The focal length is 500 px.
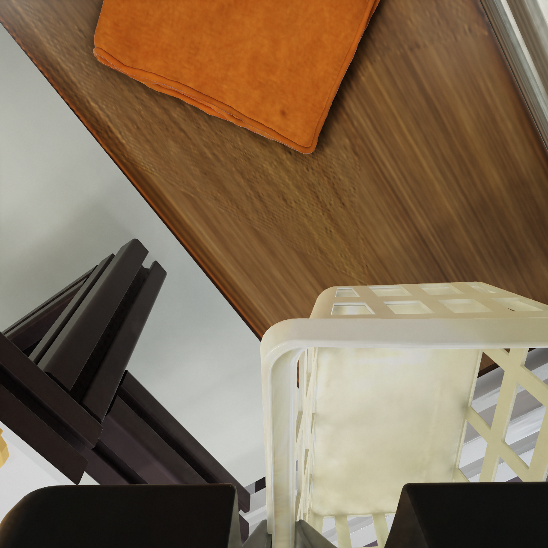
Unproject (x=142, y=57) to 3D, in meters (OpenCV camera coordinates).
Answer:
(-0.054, -0.089, 0.208)

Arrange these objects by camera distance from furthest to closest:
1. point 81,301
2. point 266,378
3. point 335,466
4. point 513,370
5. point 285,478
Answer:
point 81,301
point 335,466
point 513,370
point 285,478
point 266,378

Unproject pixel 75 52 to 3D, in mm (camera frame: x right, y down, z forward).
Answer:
(-86, -96, 218)

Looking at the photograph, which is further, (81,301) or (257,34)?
(81,301)

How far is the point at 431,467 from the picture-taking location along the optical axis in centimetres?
20.7

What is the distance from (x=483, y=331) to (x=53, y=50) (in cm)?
20.8

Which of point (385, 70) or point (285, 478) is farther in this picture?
point (385, 70)

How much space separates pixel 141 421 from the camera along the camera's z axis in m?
0.276

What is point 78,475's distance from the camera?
21.8cm

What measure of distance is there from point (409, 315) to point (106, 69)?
0.172 m

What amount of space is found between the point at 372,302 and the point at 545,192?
0.490 ft

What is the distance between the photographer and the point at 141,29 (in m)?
0.204

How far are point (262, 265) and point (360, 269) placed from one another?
0.168 feet

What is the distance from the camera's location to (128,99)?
0.226 metres

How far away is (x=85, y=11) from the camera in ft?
0.693

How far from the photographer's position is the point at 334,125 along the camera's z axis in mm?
232

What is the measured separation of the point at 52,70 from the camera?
0.725 ft
